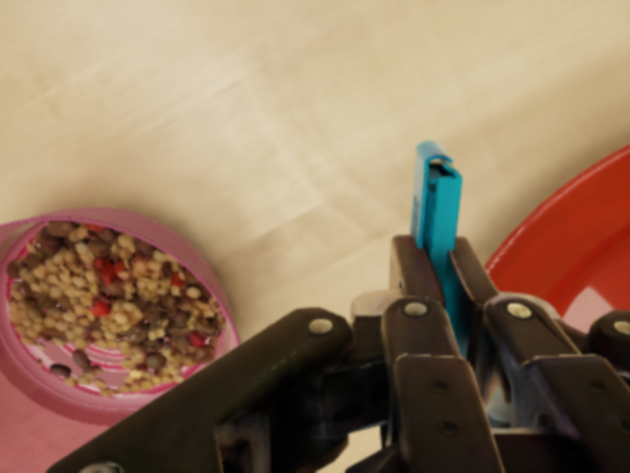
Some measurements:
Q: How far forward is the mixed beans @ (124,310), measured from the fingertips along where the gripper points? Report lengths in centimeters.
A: 8.5 centimeters
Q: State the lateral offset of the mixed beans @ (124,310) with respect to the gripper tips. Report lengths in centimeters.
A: left: 10.7 centimeters
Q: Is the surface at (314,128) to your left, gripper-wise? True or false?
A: true
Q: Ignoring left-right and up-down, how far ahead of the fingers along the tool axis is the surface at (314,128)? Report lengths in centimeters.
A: 9.9 centimeters
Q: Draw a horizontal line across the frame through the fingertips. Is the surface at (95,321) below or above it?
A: below
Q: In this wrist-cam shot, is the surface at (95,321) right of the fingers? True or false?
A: false
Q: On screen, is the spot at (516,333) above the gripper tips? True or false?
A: false
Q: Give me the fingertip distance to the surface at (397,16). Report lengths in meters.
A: 0.114 meters
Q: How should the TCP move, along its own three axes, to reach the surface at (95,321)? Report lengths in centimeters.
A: left: 12.1 centimeters / down: 6.5 centimeters / forward: 8.9 centimeters
